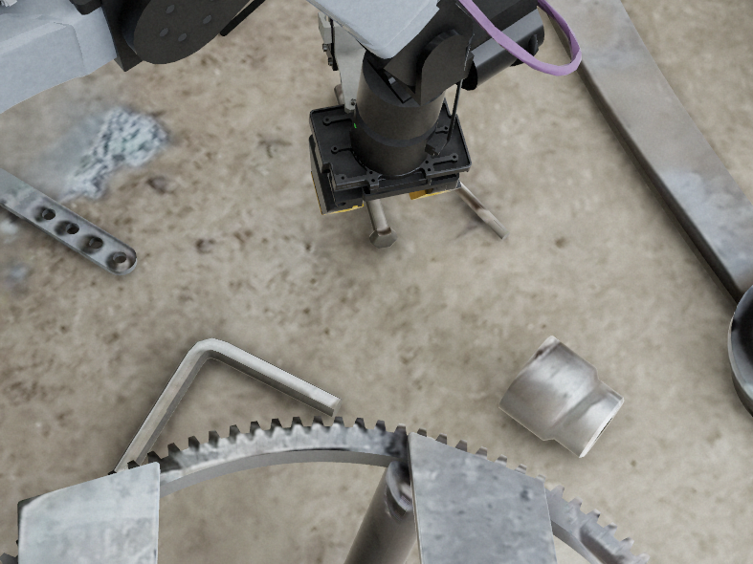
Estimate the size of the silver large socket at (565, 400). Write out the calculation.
Real size ≈ 7.1 cm
Opposite edges: (522, 368), (604, 430)
Size in the image = √((604 − 522)² + (430 − 368)²) = 103 px
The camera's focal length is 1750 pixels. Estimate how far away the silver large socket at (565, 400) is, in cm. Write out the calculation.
Depth = focal length × real size ÷ size in the image = 1750 × 7.1 ÷ 103 = 120.6 cm
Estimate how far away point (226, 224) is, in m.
1.318
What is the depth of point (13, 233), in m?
1.295
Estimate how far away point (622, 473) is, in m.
1.244
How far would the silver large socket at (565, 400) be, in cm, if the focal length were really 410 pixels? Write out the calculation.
Depth = focal length × real size ÷ size in the image = 410 × 7.1 ÷ 103 = 28.3 cm
